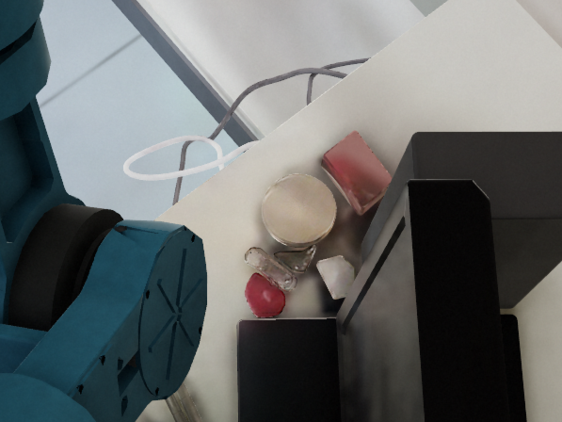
The point at (428, 276) further away than the point at (521, 140)? Yes or no?
no

The point at (489, 313) further away than the small whitish block at (339, 285)? Yes or no?
no

The point at (123, 328) further away than the red rounded blob at (268, 294)? Yes or no?
no

The dark grey cable at (332, 73) further away than the point at (39, 297)? Yes or no?
yes

